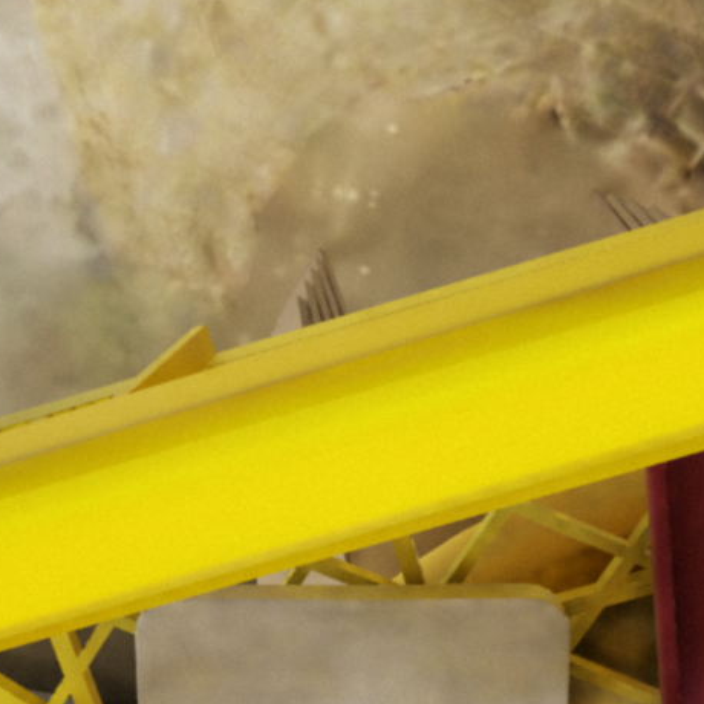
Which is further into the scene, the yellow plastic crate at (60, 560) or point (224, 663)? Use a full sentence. Given the yellow plastic crate at (60, 560) and point (224, 663), the farther one from the lens is point (224, 663).
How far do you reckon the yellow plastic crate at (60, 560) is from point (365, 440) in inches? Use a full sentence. distance from the yellow plastic crate at (60, 560) to point (365, 440) is roughly 0.9 inches
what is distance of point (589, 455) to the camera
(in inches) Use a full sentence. As far as I can tell, point (589, 455) is 2.9 inches from the camera.
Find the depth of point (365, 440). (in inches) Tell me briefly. The camera is separated from point (365, 440) by 2.9 inches.
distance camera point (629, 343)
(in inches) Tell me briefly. The depth of point (629, 343) is 2.8 inches.
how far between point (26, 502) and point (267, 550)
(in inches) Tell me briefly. The Euclidean distance from point (26, 502) to point (267, 550) measures 0.7 inches.
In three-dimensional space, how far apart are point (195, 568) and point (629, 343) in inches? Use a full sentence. The real-world distance between point (195, 568) and point (629, 343) is approximately 1.3 inches.
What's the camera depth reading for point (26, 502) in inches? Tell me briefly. Point (26, 502) appears at a camera distance of 2.9 inches.
